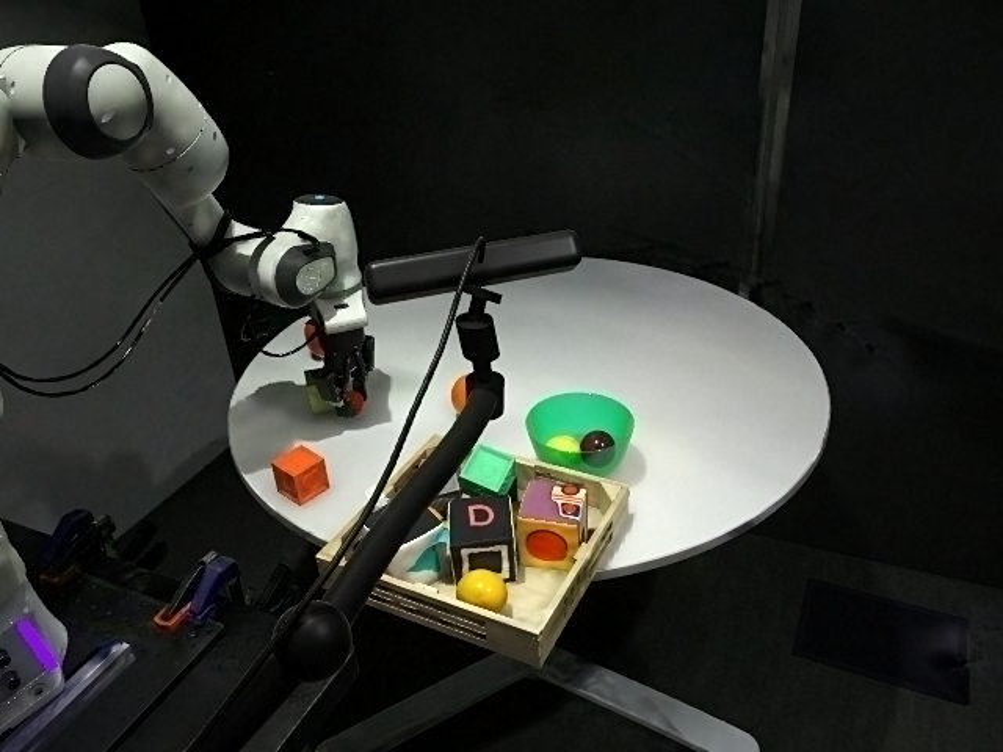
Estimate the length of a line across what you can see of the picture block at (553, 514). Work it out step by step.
True span ≈ 10.4 cm
Opposite edges: (547, 568), (557, 484)
Span in pixels = sqrt((557 - 547)^2 + (568 - 484)^2) = 85 px
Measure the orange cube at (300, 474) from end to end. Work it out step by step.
True span ≈ 7.4 cm
Opposite edges: (288, 452), (314, 498)
Span in pixels = sqrt((314 - 288)^2 + (498 - 452)^2) = 53 px
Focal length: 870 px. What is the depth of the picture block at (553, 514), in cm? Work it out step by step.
Depth = focal length * true span / span in pixels = 870 * 10.4 / 85 = 106.4 cm
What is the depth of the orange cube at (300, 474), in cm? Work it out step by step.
Depth = focal length * true span / span in pixels = 870 * 7.4 / 53 = 121.5 cm
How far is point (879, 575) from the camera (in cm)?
206.8
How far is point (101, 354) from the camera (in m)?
2.15
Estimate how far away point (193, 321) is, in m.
2.42
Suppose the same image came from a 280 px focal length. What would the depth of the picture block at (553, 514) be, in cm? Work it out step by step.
Depth = focal length * true span / span in pixels = 280 * 10.4 / 85 = 34.3 cm
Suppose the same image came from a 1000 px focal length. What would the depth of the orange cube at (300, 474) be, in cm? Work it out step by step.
Depth = focal length * true span / span in pixels = 1000 * 7.4 / 53 = 139.6 cm
